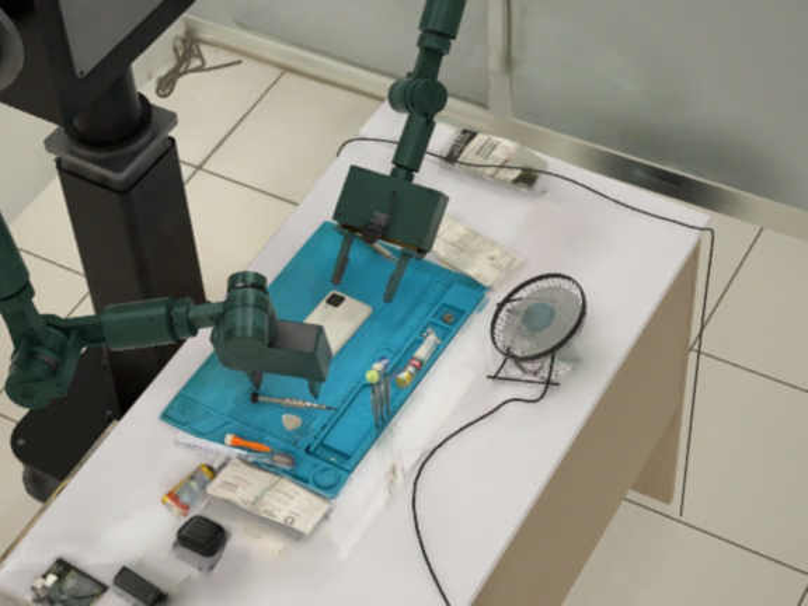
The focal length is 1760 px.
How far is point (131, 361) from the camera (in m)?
2.932
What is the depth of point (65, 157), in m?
2.613
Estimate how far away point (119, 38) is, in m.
2.420
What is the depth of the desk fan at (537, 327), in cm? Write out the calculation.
True span ≈ 13.6 cm
Edges: (491, 323), (580, 331)
Span in pixels = √((580 - 491)² + (331 - 323)²) = 89 px
Distance from the camera = focal length · true span / span in pixels = 1760 · 13.6 / 89 = 268.9 cm
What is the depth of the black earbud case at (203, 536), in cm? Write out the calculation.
True span ≈ 6.1 cm
Edges: (182, 526), (221, 545)
Span in pixels = √((221 - 182)² + (545 - 526)²) = 43 px
Distance from the camera = focal length · true span / span in pixels = 1760 · 6.1 / 43 = 249.7 cm
